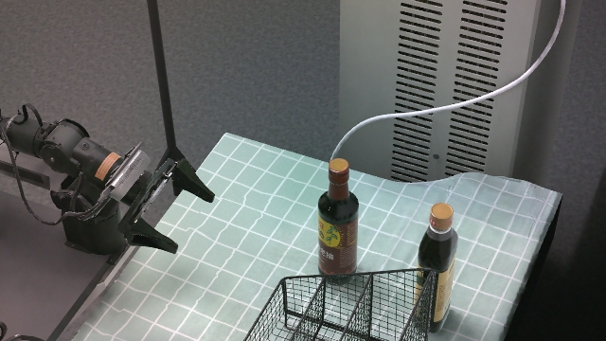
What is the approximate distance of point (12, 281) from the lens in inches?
68.10

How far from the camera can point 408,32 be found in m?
1.851

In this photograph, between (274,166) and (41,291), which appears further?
(274,166)

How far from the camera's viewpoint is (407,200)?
189.2 centimetres

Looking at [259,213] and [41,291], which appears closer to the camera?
[41,291]

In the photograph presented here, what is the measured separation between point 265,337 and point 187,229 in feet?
0.871

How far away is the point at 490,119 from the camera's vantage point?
74.83 inches

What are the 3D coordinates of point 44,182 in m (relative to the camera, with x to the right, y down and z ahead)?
(-0.408, 0.019, 1.723)

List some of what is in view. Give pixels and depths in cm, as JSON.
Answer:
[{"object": "dark soy sauce bottle", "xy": [332, 225], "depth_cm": 165.7}, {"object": "black wire container", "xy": [323, 280], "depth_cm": 157.0}]

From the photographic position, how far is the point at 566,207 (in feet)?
9.526

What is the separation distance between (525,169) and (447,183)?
12.35 inches

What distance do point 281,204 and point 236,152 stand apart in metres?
0.157

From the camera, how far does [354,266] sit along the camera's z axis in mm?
1746

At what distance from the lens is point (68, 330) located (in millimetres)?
2641

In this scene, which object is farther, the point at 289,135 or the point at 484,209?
the point at 289,135

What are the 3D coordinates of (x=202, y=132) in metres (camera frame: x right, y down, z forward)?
(-0.289, -0.110, 3.137)

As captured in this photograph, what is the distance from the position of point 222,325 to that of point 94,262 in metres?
0.233

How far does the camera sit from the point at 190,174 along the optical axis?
1665 millimetres
